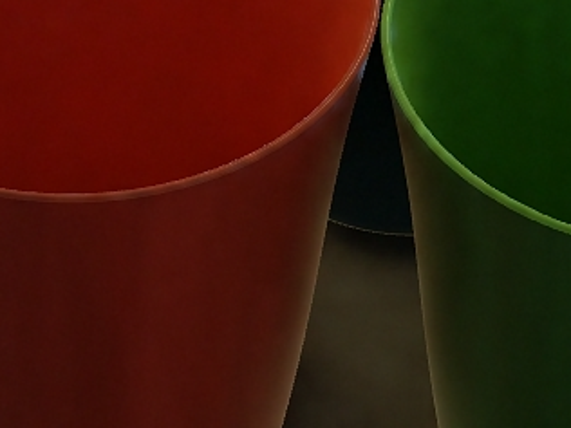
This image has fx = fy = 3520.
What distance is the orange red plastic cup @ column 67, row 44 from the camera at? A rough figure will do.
50 cm
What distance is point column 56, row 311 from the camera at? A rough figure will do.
45 cm
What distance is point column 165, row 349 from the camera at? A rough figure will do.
46 cm
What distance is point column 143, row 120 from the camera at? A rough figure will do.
51 cm
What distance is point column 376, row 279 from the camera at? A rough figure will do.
54 cm
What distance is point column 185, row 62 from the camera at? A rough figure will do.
50 cm
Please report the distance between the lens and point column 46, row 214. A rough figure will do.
43 cm
